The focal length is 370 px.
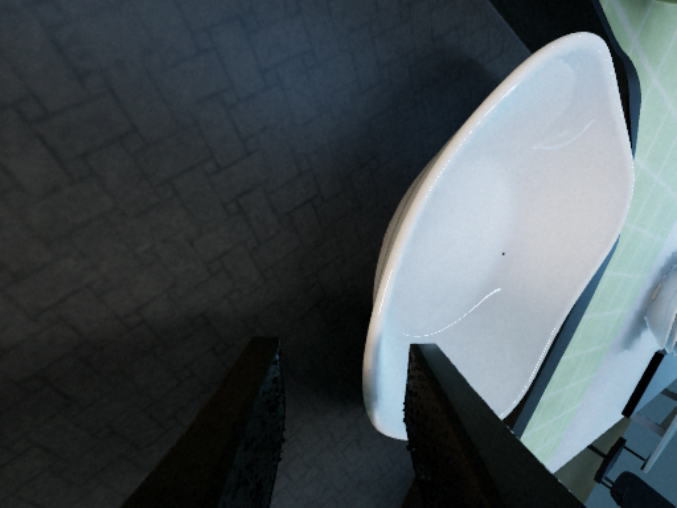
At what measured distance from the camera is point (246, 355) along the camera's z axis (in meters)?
0.070

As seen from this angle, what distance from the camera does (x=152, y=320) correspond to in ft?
0.277

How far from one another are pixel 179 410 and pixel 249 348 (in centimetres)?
4.2

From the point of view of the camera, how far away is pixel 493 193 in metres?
0.143

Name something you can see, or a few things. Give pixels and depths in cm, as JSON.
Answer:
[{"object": "white dish", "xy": [501, 191], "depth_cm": 14.6}]

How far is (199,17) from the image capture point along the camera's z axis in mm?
69

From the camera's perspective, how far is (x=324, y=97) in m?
0.090

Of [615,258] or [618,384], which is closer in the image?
[615,258]

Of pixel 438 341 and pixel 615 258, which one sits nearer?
pixel 438 341

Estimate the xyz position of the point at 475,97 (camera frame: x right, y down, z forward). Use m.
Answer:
(0.045, -0.051, 0.122)

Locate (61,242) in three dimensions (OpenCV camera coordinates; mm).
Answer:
(-51, -2, 69)

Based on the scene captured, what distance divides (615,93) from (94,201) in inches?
5.63

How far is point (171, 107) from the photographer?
2.81 inches

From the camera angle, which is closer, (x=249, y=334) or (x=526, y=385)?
(x=249, y=334)

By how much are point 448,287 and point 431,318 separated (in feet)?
0.046

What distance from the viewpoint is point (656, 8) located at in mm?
185

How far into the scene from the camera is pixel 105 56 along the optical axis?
63 millimetres

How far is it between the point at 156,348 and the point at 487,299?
135 mm
